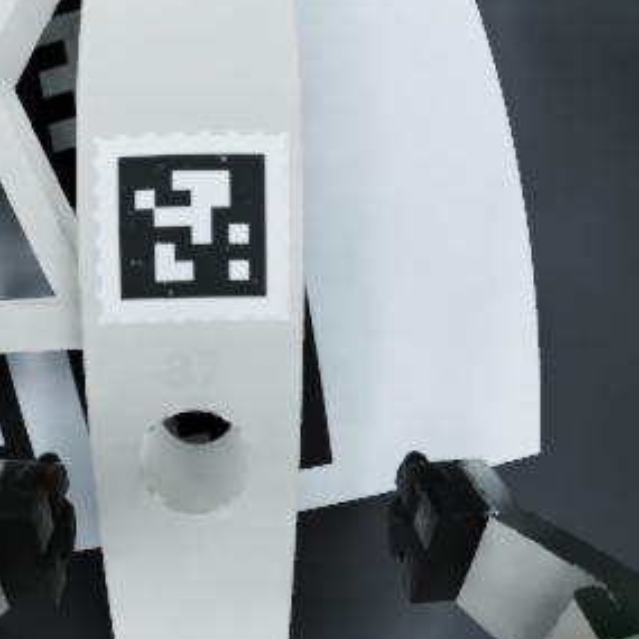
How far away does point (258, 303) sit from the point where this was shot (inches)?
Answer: about 2.7 in
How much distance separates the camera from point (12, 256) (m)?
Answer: about 0.088 m
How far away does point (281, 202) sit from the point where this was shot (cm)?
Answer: about 6.8 cm
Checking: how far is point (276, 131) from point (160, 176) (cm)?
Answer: about 1.6 cm
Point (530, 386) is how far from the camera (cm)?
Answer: about 11.5 cm
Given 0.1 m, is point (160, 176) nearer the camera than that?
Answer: yes
